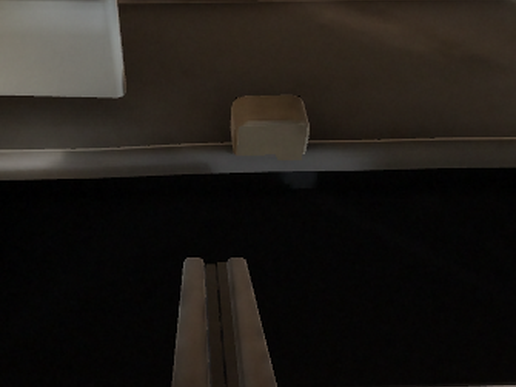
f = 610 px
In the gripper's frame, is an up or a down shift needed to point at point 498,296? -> down
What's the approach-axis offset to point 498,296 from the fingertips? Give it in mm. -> 117mm
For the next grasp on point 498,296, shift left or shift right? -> right
